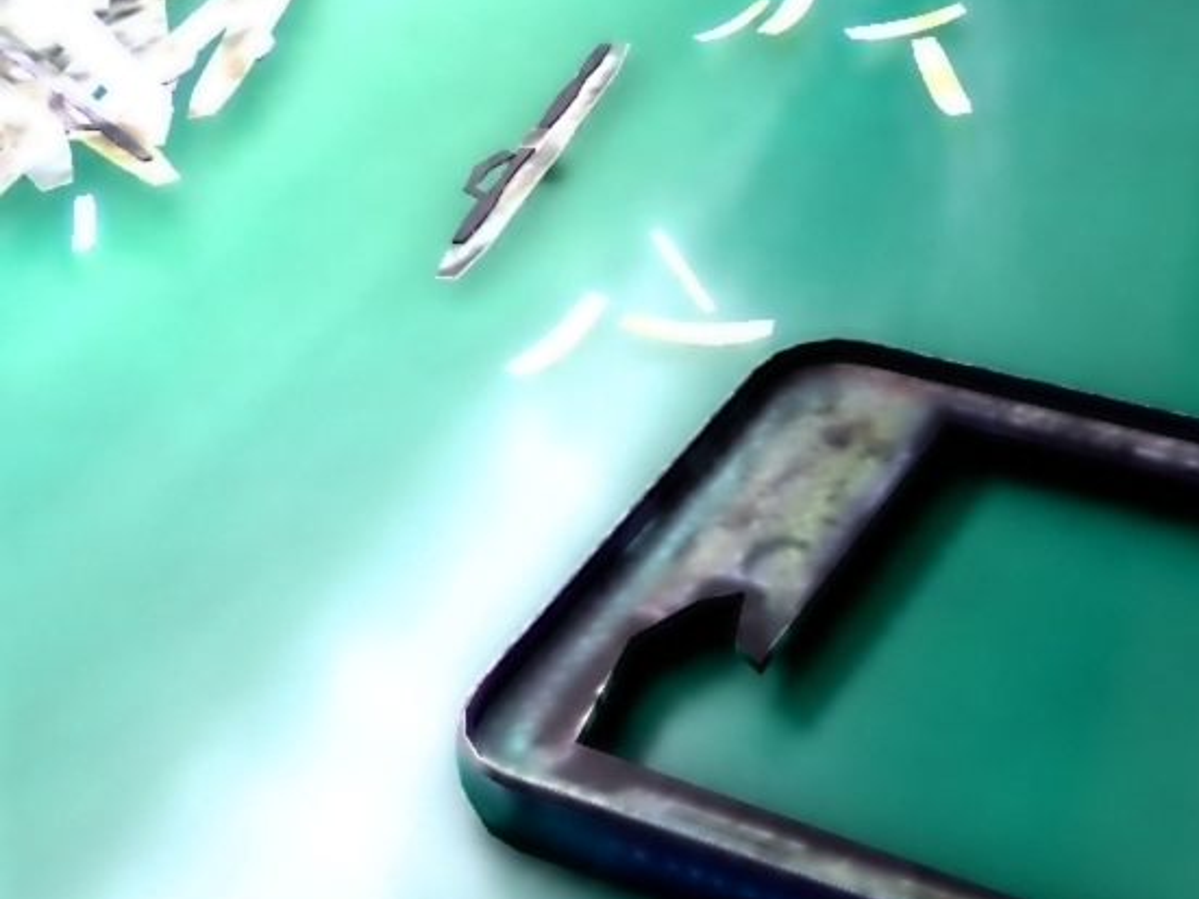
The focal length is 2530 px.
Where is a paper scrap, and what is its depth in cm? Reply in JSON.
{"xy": [943, 92], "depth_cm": 36.6}
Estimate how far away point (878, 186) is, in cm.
34.9
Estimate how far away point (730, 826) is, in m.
0.240
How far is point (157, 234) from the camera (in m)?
0.359
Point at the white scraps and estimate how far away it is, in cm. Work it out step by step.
Location: (634, 323)
Endpoints: (620, 326), (770, 333)
Size in the image = √((770 − 620)² + (333 − 326)²) = 150 px
True size ≈ 1.9 cm
Distance = focal length × true size ÷ size in the image = 2530 × 1.9 ÷ 150 = 32.0 cm
